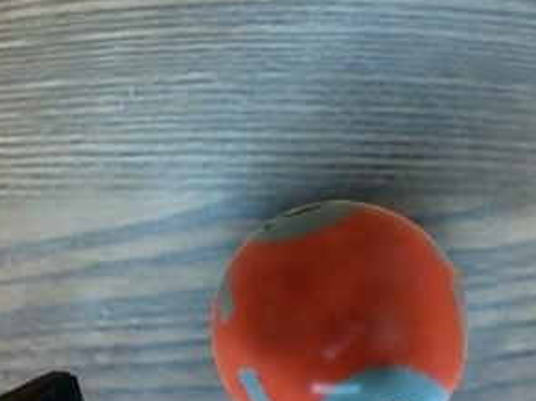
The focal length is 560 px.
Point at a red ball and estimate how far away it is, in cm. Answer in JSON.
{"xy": [330, 344], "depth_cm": 9.8}
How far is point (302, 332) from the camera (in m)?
0.100
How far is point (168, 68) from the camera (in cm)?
15.1
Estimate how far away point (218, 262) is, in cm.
15.8
